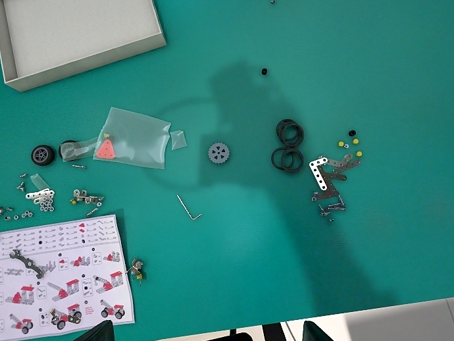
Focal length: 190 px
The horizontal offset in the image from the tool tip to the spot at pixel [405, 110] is 29.8 cm right.
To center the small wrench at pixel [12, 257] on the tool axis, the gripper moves 33.6 cm left and 9.5 cm down.
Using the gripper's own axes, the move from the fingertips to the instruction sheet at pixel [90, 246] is 21.2 cm left, 7.8 cm down and 21.3 cm forward.
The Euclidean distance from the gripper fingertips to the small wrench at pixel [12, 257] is 40.7 cm.
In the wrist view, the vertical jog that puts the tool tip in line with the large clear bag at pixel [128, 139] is 9.1 cm up.
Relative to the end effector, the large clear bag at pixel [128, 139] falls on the left.
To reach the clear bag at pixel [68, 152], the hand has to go left.
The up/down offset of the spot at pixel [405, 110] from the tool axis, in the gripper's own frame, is 13.7 cm up.
